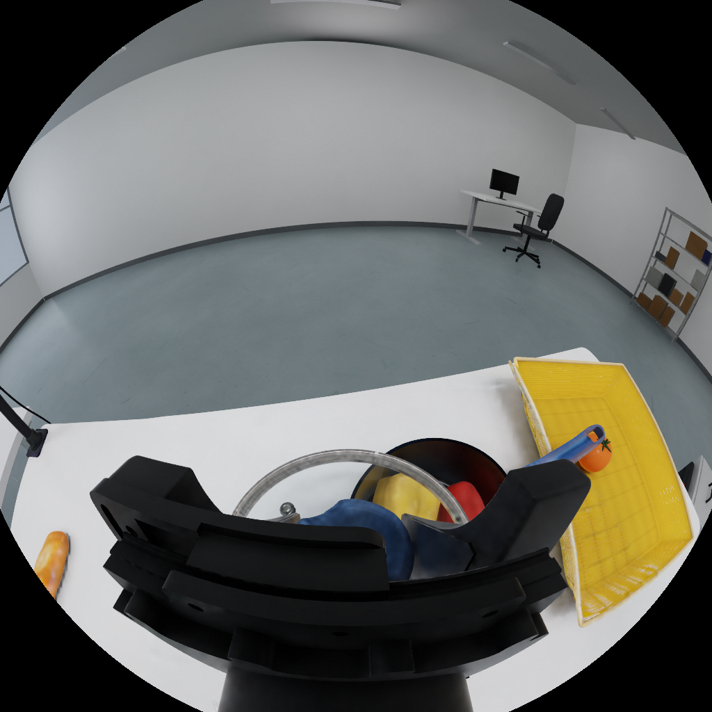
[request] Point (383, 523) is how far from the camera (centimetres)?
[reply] 12
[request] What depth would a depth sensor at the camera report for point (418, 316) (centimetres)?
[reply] 194
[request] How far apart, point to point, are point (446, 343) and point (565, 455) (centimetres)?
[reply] 153
